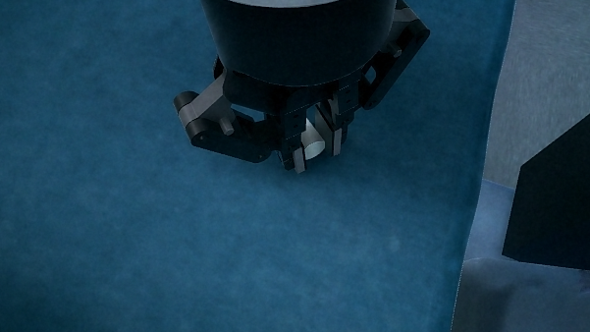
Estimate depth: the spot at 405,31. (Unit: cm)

I'd say 21.3 centimeters.

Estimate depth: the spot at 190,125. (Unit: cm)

I'd say 19.6 centimeters.

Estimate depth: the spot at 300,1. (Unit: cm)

I'd say 11.5 centimeters.

